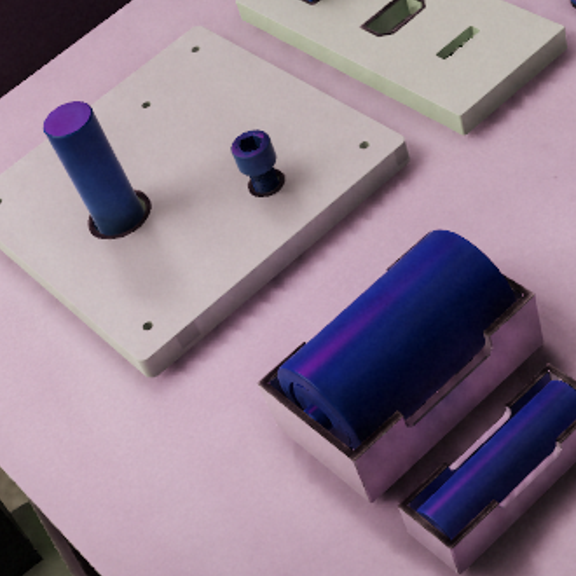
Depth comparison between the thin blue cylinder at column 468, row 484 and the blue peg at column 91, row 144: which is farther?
blue peg
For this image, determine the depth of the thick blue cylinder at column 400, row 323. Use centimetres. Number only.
31.9
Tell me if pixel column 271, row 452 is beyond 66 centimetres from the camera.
Nope
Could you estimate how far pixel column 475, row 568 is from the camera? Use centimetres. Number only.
30.5
